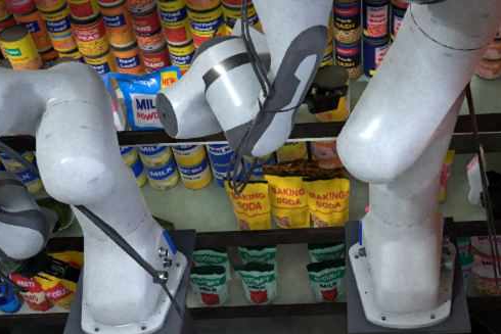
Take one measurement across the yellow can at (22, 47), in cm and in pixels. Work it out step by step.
True span ≈ 5.0 cm
Edge pixels: (7, 54), (33, 43)
Span in the image = √((33 - 7)² + (54 - 43)²) = 28 px
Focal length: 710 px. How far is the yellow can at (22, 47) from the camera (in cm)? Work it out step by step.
Depth = focal length × true span / span in the image = 710 × 5.0 / 28 = 126.8 cm
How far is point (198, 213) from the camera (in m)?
1.57
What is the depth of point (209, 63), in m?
0.99
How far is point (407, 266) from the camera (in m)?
1.12
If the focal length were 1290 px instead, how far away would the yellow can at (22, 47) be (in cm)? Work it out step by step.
Depth = focal length × true span / span in the image = 1290 × 5.0 / 28 = 230.4 cm
